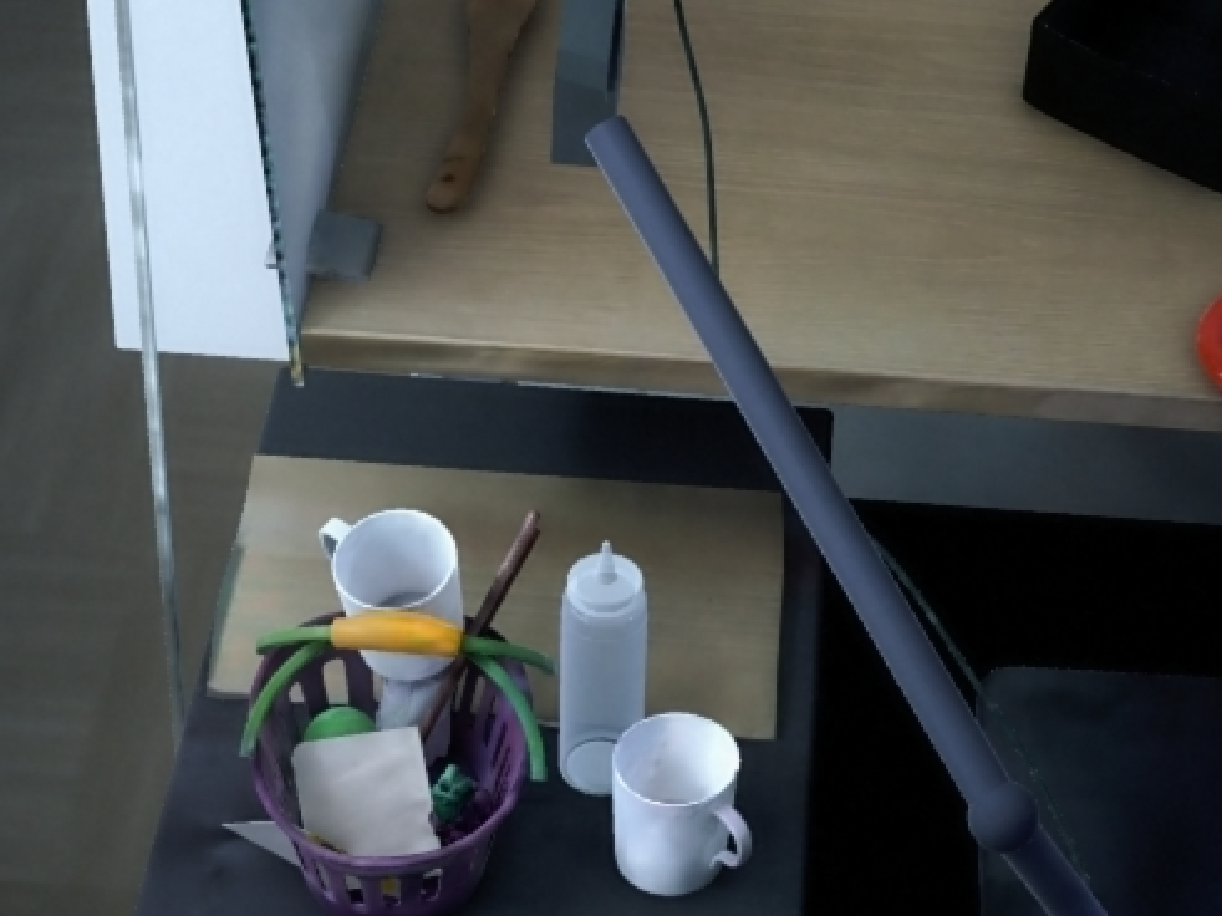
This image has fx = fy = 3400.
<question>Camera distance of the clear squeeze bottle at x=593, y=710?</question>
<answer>Roughly 2.02 m</answer>
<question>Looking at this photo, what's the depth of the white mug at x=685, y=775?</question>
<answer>Roughly 2.04 m</answer>
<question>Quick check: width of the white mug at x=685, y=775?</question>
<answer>Roughly 0.07 m</answer>
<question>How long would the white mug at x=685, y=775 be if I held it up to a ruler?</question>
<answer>Roughly 0.10 m</answer>
